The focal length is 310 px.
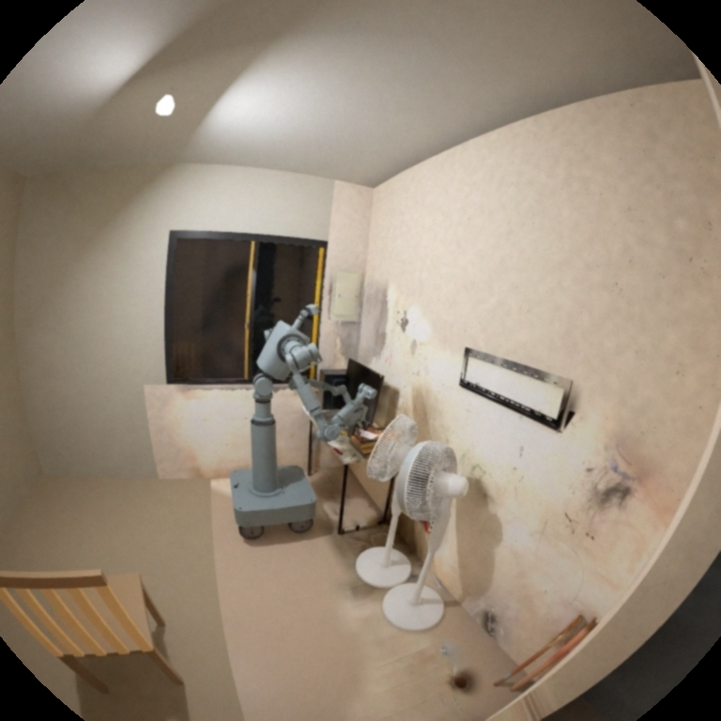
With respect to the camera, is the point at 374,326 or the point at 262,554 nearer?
the point at 262,554

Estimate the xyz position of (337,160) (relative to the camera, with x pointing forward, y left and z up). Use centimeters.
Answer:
(190.1, 16.3, 142.1)

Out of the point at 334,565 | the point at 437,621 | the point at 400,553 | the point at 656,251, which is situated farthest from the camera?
the point at 400,553

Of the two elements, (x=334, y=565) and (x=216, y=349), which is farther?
(x=216, y=349)

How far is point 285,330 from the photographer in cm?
166.7

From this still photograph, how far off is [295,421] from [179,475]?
1196 mm

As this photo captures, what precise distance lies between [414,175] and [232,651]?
3052 millimetres

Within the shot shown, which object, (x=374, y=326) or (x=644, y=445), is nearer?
(x=644, y=445)

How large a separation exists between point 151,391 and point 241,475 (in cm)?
99.8

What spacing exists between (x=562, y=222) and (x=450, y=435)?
3.957 feet

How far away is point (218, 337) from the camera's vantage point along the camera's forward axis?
2285 mm

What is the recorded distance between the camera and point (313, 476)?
9.042 feet

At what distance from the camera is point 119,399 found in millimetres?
1995

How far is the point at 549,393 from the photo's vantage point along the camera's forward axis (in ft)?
3.551

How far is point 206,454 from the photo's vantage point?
2.407m

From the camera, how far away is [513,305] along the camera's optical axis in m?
1.252

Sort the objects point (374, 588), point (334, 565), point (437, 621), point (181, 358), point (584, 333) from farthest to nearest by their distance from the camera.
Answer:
point (181, 358)
point (334, 565)
point (374, 588)
point (437, 621)
point (584, 333)

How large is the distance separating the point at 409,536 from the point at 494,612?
87.2 cm

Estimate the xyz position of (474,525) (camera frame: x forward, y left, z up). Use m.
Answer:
(1.416, -0.601, -0.868)

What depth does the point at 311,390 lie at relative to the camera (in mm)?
1446

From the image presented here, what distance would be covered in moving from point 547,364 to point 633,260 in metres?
0.534

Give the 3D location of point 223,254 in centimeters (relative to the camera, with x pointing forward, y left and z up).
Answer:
(215.3, 104.9, 81.1)

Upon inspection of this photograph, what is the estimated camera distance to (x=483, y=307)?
142.2 cm
